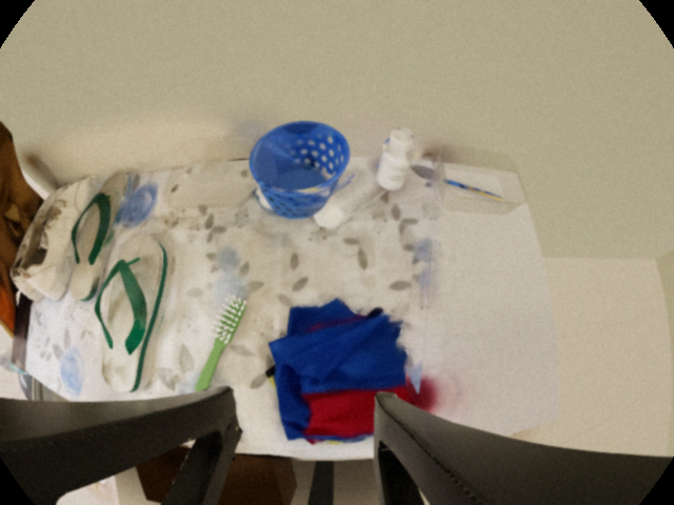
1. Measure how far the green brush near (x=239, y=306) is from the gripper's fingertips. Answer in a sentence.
Measured from the fingertips, the green brush near (x=239, y=306) is 0.305 m away.
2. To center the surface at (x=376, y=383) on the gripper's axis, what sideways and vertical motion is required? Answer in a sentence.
The in-plane displacement from the gripper axis to the surface at (x=376, y=383) amounts to 0.057 m right and 0.125 m down.
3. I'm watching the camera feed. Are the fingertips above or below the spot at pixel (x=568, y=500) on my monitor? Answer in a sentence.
The fingertips appear above the spot at pixel (x=568, y=500) in the 2D image.
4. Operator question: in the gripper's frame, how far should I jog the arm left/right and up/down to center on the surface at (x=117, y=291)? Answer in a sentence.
The alignment correction needed for the surface at (x=117, y=291) in gripper coordinates is 0.345 m left and 0.031 m down.
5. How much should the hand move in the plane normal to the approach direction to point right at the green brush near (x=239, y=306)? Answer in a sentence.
The sideways and vertical offset from the gripper's axis to the green brush near (x=239, y=306) is 0.121 m left and 0.040 m down.
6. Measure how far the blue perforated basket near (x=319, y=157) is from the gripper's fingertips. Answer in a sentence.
Measured from the fingertips, the blue perforated basket near (x=319, y=157) is 0.399 m away.
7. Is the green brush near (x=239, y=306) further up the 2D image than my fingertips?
Yes.
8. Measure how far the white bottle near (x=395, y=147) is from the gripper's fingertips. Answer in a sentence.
Measured from the fingertips, the white bottle near (x=395, y=147) is 0.348 m away.
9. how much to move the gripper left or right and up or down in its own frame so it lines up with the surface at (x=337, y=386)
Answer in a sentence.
In gripper coordinates, pointing the fingers straight at the surface at (x=337, y=386) calls for a shift of 0.010 m right and 0.123 m down.
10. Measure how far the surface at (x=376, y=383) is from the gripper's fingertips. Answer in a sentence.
Measured from the fingertips, the surface at (x=376, y=383) is 0.270 m away.
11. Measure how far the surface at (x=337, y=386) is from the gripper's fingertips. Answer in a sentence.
Measured from the fingertips, the surface at (x=337, y=386) is 0.255 m away.
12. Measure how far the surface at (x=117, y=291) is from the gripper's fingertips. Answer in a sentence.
Measured from the fingertips, the surface at (x=117, y=291) is 0.439 m away.
